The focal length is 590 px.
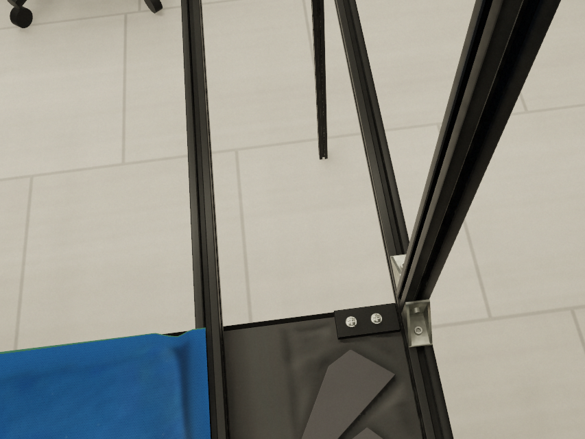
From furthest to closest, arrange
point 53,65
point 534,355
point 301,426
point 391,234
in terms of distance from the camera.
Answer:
point 53,65, point 534,355, point 391,234, point 301,426

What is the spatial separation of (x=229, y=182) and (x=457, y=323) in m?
0.609

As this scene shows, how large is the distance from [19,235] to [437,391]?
1.203 meters

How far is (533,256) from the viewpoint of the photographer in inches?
50.50

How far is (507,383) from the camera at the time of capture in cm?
116.9

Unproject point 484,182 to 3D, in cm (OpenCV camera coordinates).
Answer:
(44.8, -8.7, 137.1)

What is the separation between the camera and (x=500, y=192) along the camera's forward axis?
4.450 ft

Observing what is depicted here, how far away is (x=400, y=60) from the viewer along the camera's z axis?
1.545 metres

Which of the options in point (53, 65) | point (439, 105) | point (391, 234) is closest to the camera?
point (391, 234)

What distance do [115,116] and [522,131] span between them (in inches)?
39.93

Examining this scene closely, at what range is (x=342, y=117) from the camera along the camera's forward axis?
147.7 centimetres

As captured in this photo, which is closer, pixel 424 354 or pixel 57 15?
pixel 424 354

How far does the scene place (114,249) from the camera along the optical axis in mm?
1358

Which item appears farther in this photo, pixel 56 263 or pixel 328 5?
pixel 328 5

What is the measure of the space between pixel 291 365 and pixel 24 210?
113.8 centimetres

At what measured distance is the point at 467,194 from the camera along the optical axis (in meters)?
0.299

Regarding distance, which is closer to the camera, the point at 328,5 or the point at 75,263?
the point at 75,263

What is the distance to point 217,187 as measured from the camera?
4.631 feet

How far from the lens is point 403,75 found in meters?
1.522

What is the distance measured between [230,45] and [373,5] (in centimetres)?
41.3

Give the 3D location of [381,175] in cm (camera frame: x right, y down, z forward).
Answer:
(8.1, -4.0, 53.9)

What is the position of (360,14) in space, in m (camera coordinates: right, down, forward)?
(0.187, -0.565, 1.625)

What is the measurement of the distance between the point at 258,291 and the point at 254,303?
0.028 meters
